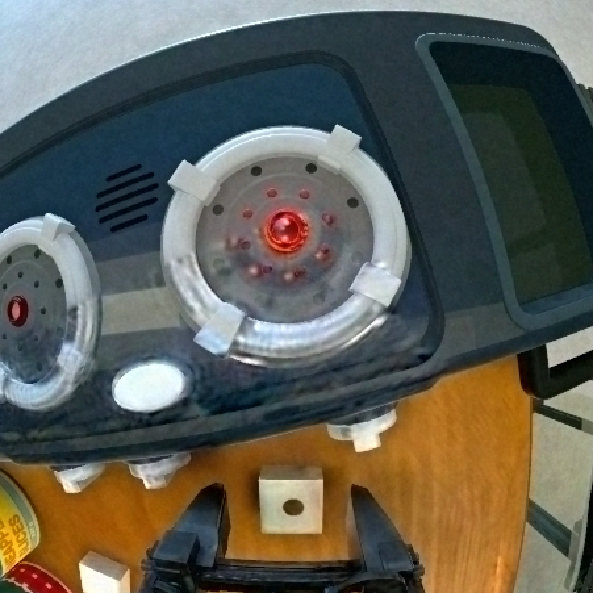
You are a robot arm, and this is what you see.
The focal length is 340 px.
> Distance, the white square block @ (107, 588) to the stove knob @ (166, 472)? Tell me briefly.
About 0.118 meters apart.
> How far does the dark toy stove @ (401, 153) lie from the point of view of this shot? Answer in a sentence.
The depth is 0.116 meters.
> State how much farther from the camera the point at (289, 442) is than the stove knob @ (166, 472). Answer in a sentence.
The point at (289, 442) is farther by 0.030 meters.
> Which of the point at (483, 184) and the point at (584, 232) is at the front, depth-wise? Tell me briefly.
The point at (483, 184), it seems.
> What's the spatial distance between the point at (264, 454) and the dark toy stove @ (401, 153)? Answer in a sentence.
It's about 0.144 meters.
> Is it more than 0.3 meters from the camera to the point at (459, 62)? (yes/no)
no
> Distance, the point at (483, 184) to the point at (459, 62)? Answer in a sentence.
The distance is about 0.083 meters.
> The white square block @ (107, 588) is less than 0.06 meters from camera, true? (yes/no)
no
